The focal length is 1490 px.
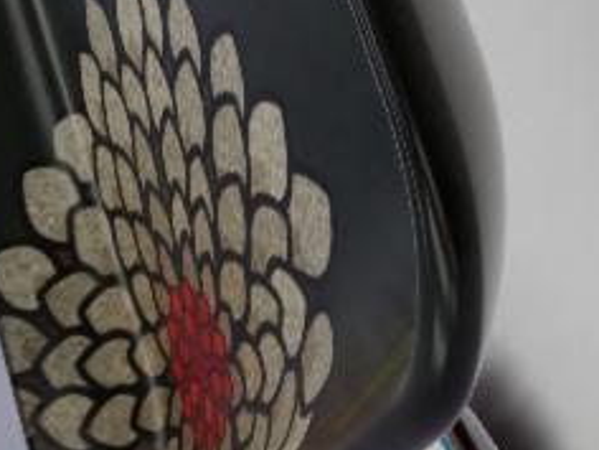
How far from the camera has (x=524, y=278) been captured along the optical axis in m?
0.55

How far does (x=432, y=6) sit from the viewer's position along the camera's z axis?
0.13 m

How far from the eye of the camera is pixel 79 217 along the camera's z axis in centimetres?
29.5

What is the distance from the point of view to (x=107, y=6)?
263mm

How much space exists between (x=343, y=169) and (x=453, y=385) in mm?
64

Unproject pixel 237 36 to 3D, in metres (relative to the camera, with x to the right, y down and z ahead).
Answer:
(-0.009, -0.027, 0.212)

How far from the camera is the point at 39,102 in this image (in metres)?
0.30

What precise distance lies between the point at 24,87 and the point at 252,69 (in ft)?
0.35

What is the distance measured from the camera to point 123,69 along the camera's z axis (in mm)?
263

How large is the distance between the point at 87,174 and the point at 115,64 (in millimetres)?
33

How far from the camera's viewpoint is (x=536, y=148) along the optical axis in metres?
0.52

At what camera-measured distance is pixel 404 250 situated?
0.17 meters

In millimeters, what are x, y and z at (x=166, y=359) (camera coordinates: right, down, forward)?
(-24, 24, 274)

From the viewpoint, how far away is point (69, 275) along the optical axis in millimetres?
296

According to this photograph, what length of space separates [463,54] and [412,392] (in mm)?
31

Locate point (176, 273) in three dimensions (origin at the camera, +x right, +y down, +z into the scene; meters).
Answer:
(-0.021, 0.008, 0.259)
